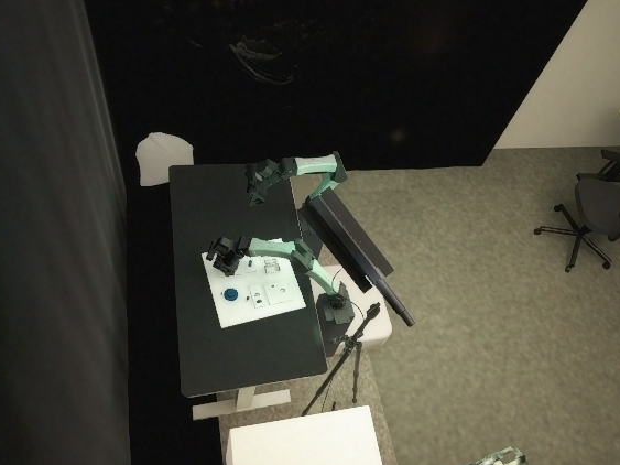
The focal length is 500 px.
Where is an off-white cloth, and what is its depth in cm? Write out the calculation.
Location: (162, 146)
Edge pixels: (138, 161), (192, 152)
Apparent span = sqrt((192 - 138)**2 + (161 - 152)**2) = 55 px
Actual span ~ 32.7 cm
Depth = focal length * actual span / apparent span = 500 * 32.7 / 55 = 297.3 cm
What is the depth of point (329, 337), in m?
2.487
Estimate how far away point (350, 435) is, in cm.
219.2
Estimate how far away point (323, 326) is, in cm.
235.5
